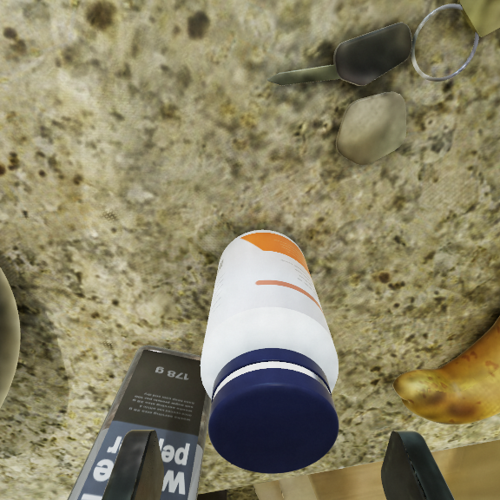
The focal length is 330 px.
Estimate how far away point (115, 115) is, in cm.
15.8
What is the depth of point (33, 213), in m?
0.18
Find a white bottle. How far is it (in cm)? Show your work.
Location: (253, 301)
Edges: (208, 318), (322, 311)
Size in the image = √((322 − 208)² + (318 − 311)²) = 114 px
Physical size ≈ 4.4 cm
Depth = focal length × physical size ÷ size in the image = 330 × 4.4 ÷ 114 = 12.7 cm
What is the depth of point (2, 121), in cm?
15.9
